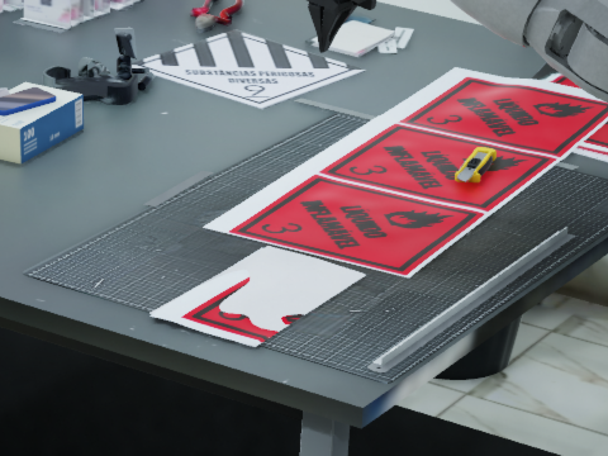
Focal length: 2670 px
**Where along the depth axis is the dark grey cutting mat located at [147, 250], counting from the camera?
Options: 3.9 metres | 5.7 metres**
3.9 metres

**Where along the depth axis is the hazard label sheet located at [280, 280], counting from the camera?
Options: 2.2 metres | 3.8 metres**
3.8 metres

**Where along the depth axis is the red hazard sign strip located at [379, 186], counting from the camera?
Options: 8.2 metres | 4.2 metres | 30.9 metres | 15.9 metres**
4.2 metres

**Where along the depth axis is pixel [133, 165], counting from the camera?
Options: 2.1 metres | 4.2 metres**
4.2 metres

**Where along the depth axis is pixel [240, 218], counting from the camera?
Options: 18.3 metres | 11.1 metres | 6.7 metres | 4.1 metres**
4.1 metres

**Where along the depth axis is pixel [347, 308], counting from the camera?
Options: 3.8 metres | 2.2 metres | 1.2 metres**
3.8 metres

